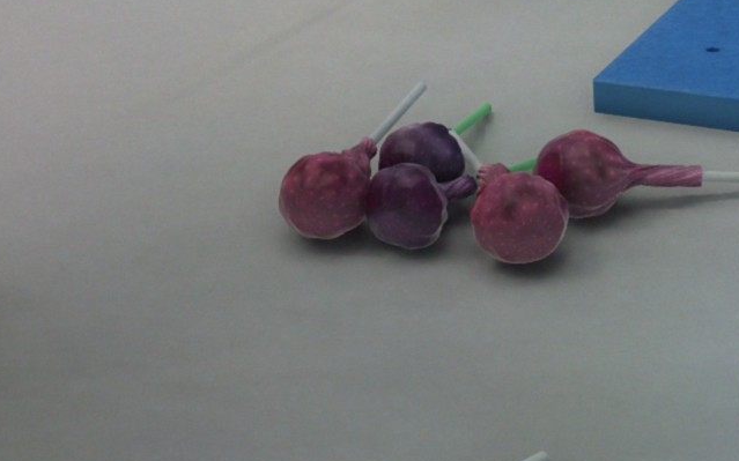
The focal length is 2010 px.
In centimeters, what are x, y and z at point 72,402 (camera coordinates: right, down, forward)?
(-7.7, 4.5, 52.3)

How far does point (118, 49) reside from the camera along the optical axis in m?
0.745

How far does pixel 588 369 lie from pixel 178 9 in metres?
0.317

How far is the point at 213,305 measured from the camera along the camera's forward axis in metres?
0.562

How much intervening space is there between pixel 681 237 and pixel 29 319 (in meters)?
0.186

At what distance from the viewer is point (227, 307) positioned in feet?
1.839

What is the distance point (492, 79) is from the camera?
68.8cm

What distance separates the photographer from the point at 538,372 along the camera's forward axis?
515 millimetres

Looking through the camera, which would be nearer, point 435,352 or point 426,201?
point 435,352

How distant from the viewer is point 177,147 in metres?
0.661

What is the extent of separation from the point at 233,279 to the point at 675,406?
0.469ft

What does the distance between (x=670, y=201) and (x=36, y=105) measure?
236mm

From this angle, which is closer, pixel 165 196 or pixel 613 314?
pixel 613 314

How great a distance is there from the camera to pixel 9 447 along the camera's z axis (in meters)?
0.506

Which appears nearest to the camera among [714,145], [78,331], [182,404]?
[182,404]

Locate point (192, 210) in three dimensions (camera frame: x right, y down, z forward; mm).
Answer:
(-54, -6, 618)

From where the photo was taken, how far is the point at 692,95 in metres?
0.634
